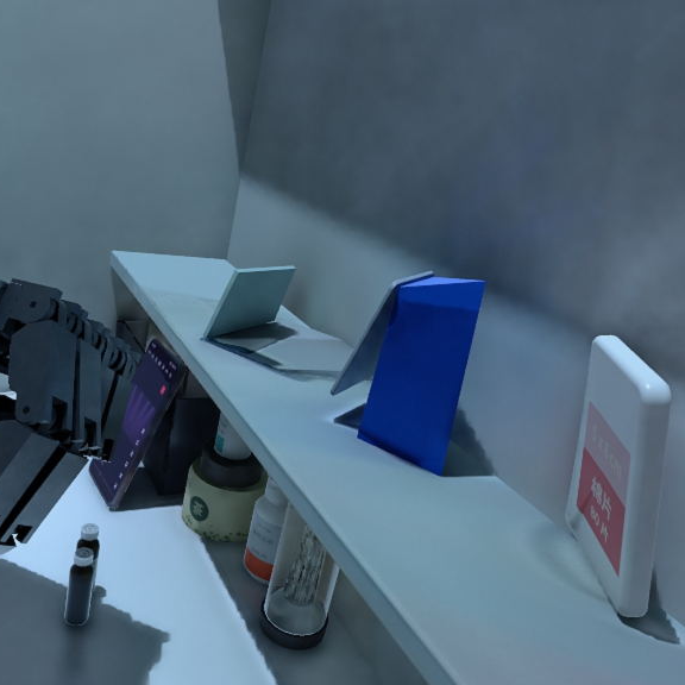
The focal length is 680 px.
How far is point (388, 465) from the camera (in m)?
0.436
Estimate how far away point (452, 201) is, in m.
0.498
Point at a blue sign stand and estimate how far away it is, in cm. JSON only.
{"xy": [419, 328], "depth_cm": 43.0}
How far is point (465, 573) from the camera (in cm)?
34.4
